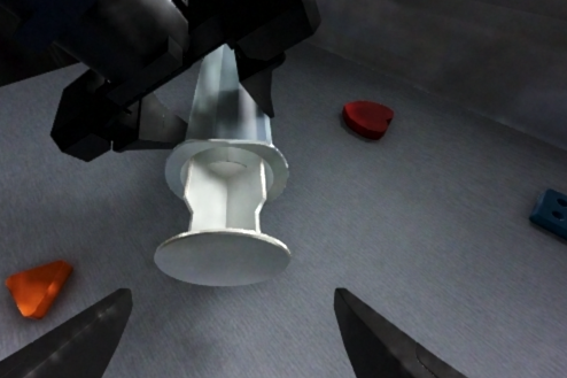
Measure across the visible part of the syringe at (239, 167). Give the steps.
True size ≈ 8.0 cm
Opposite edges: (166, 159), (288, 173)
Size in the image = √((288 - 166)² + (173 - 159)²) = 123 px
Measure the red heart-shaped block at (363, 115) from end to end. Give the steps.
True size ≈ 6.0 cm
Opposite edges: (344, 106), (387, 127)
Size in the image = √((387 - 344)² + (127 - 106)²) = 48 px
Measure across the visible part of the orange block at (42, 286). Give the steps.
True size ≈ 3.3 cm
Opposite edges: (36, 267), (50, 308)
Size in the image = √((50 - 36)² + (308 - 267)²) = 43 px
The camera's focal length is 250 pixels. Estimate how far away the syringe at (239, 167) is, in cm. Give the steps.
Depth = focal length × true size / size in the image = 250 × 8.0 / 123 = 16.3 cm
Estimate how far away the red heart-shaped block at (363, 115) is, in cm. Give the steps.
Depth = focal length × true size / size in the image = 250 × 6.0 / 48 = 31.2 cm
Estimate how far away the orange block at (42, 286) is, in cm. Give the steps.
Depth = focal length × true size / size in the image = 250 × 3.3 / 43 = 19.2 cm
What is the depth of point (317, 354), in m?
0.172
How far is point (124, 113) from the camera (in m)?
0.174
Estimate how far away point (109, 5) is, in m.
0.106
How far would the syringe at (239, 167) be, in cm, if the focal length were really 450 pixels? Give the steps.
Depth = focal length × true size / size in the image = 450 × 8.0 / 123 = 29.3 cm
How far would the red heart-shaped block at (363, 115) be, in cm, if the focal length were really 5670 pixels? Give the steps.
Depth = focal length × true size / size in the image = 5670 × 6.0 / 48 = 708.8 cm
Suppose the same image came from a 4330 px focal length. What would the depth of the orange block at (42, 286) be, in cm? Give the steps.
Depth = focal length × true size / size in the image = 4330 × 3.3 / 43 = 332.3 cm
